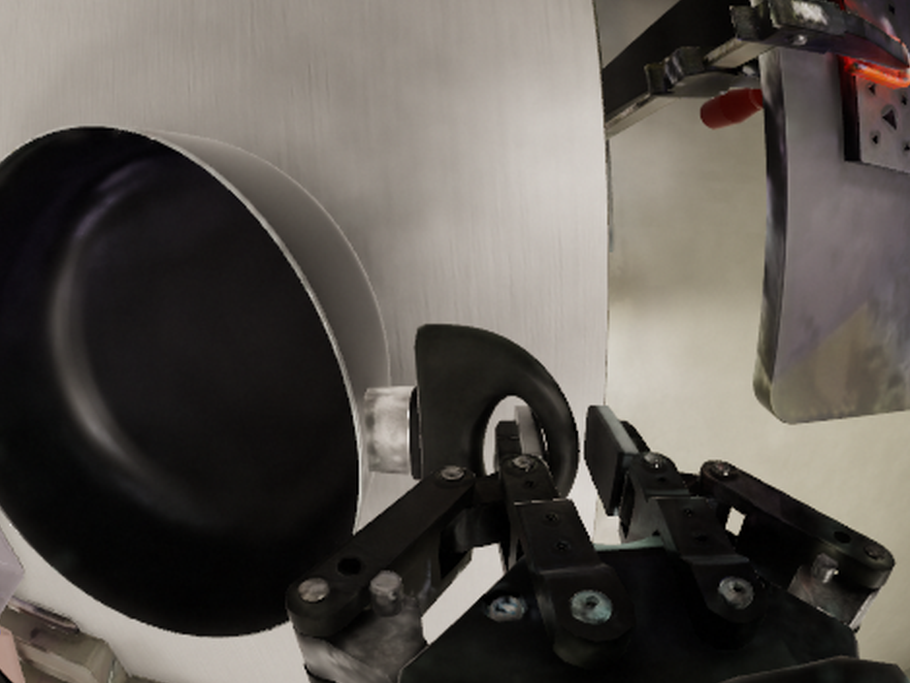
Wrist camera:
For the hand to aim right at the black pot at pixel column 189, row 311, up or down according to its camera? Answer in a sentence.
I'd say up.
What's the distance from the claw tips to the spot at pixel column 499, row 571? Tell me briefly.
About 18.3 centimetres straight-line.
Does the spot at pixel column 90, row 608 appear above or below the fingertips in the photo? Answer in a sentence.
The spot at pixel column 90, row 608 appears below the fingertips in the photo.
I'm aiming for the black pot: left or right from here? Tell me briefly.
Left.
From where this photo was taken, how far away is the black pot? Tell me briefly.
25.6 centimetres from the camera.
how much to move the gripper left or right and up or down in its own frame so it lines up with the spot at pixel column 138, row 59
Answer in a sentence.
It's 22.0 centimetres to the left and 17.6 centimetres up in the gripper's frame.
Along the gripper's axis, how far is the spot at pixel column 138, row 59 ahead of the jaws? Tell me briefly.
9.9 centimetres in the pointing direction.
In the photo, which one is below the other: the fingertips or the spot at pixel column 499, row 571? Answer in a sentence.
In the photo, the spot at pixel column 499, row 571 is below the fingertips.
